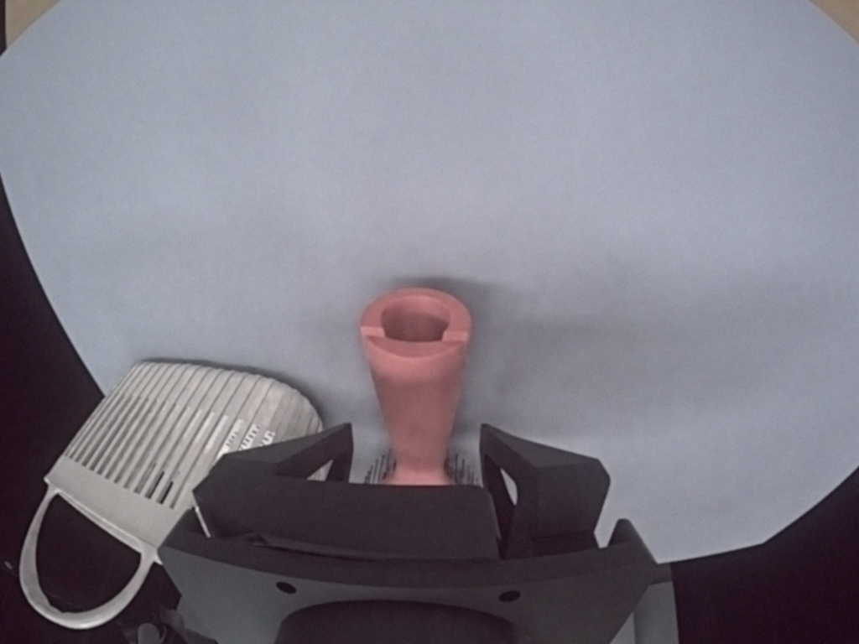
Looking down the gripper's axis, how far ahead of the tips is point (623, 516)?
0.055 meters.
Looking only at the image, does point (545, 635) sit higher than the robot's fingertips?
No.
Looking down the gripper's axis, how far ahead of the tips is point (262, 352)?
0.018 meters.
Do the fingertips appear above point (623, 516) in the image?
Yes.
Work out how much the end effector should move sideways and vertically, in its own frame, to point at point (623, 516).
0.161 meters right, then 0.124 meters down.
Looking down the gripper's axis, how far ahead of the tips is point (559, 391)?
0.006 meters.
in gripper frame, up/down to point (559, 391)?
0.018 meters up.
